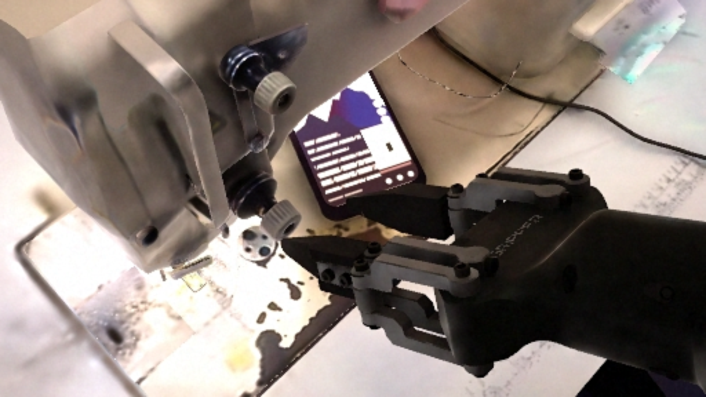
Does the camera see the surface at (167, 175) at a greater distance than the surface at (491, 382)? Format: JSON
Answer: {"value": false}
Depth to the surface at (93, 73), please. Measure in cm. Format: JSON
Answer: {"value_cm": 24.5}
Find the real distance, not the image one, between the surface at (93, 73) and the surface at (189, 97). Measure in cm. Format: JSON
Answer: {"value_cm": 3.6}
